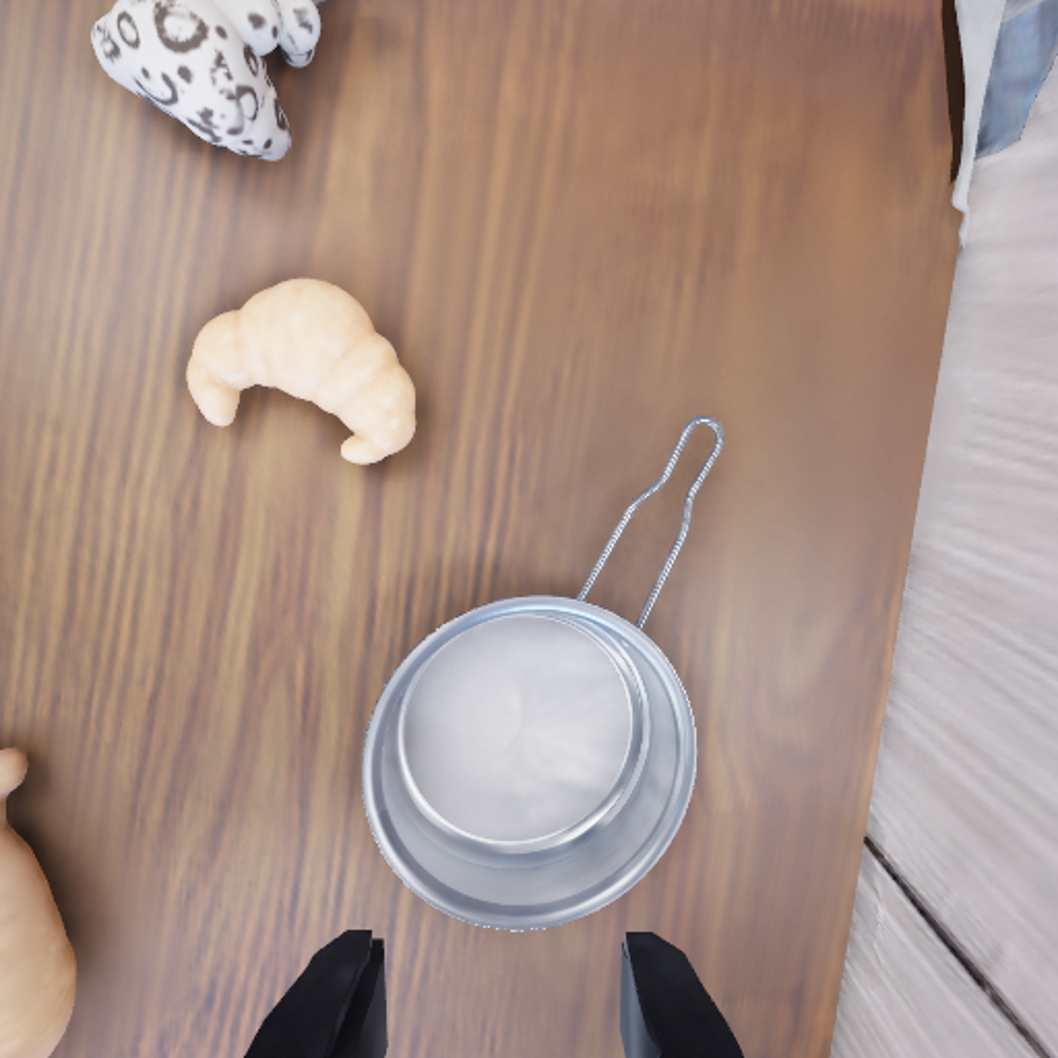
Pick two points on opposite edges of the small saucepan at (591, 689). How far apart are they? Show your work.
True size ≈ 8.4 cm
Edge pixels: (516, 597), (688, 807)
Size in pixels = √((688 − 516)² + (807 − 597)²) = 271 px
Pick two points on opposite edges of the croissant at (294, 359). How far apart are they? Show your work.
True size ≈ 6.2 cm
Edge pixels: (198, 333), (414, 392)
Size in pixels = √((414 − 198)² + (392 − 333)²) = 224 px
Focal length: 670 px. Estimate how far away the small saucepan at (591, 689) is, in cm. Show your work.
Depth = focal length × true size ÷ size in pixels = 670 × 8.4 ÷ 271 = 20.8 cm
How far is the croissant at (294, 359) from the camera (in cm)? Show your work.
Depth = focal length × true size ÷ size in pixels = 670 × 6.2 ÷ 224 = 18.5 cm
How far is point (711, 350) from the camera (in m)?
0.229
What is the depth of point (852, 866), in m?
0.248
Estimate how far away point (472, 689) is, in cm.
22.1
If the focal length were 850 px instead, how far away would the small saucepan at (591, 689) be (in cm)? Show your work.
Depth = focal length × true size ÷ size in pixels = 850 × 8.4 ÷ 271 = 26.3 cm
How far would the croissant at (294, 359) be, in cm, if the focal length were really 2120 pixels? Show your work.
Depth = focal length × true size ÷ size in pixels = 2120 × 6.2 ÷ 224 = 58.7 cm
